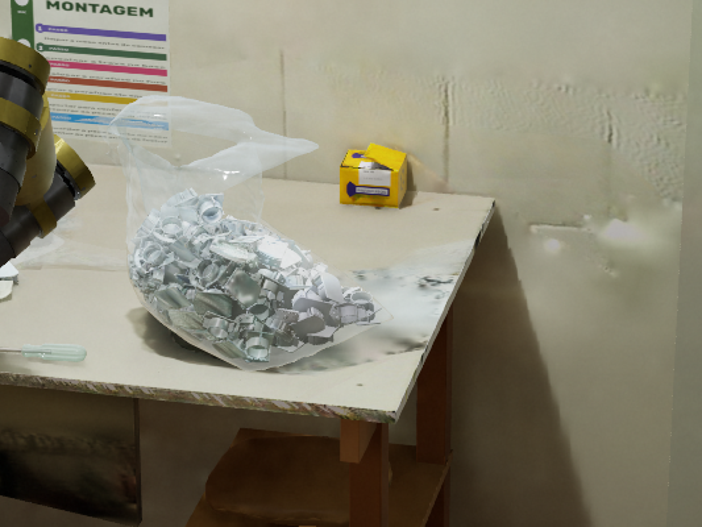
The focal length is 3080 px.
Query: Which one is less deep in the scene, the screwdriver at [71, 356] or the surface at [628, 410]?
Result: the screwdriver at [71, 356]
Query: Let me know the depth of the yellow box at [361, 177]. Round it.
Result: 13 feet
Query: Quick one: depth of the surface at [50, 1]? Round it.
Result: 13 feet
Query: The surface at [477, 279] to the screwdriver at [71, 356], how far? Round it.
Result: 2 feet
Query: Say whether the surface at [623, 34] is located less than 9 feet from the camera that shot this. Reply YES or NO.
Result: NO
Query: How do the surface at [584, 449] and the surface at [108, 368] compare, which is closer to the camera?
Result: the surface at [108, 368]
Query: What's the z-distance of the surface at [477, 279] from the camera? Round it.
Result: 13 feet
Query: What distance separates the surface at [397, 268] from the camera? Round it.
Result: 12 feet
